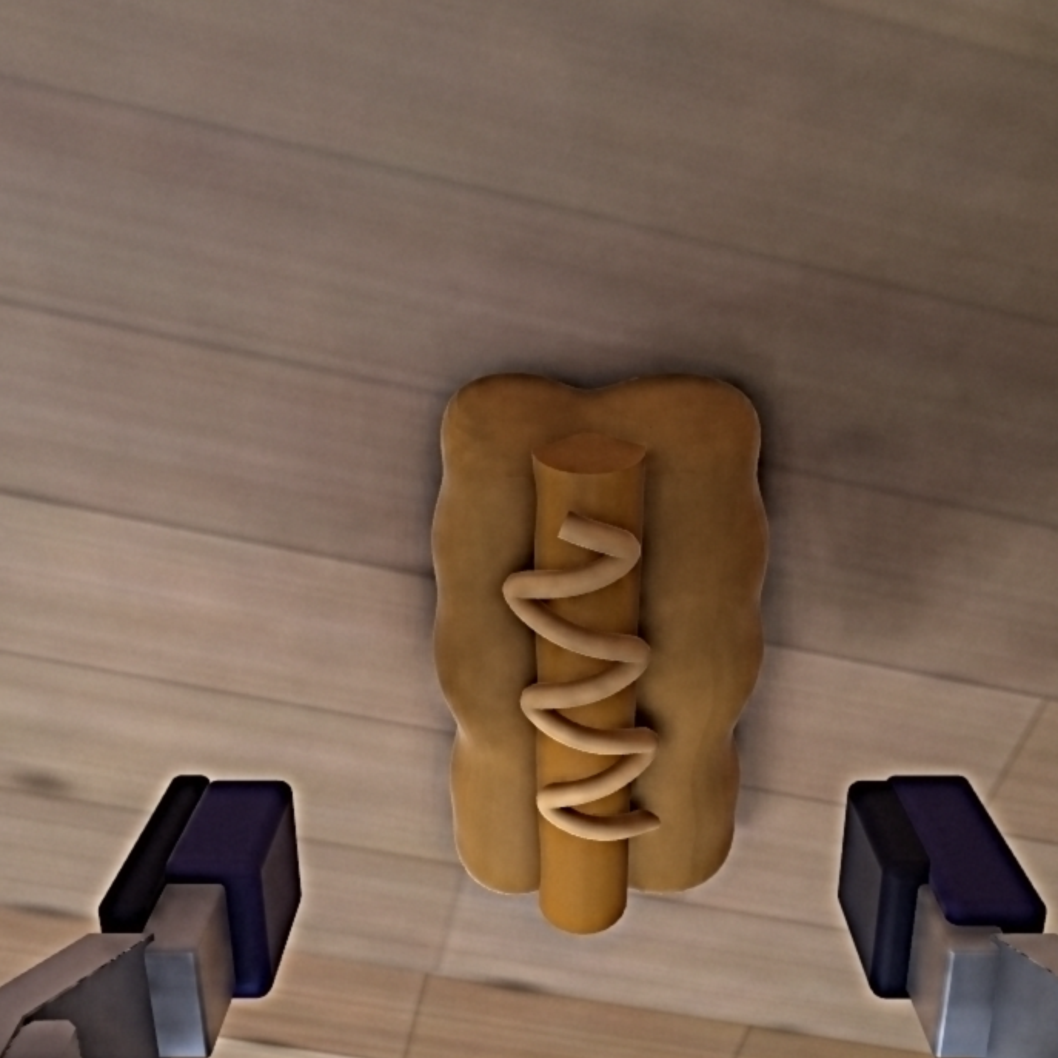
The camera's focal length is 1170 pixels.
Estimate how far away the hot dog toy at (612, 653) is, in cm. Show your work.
True size ~ 5.3 cm
Edge pixels: (433, 653), (763, 653)
Size in the image = 763 - 433 = 330 px
Distance from the camera = focal length * true size / size in the image = 1170 * 5.3 / 330 = 18.8 cm
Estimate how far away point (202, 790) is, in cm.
16.2
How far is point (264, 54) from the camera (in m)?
0.154
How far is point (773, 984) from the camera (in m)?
0.250
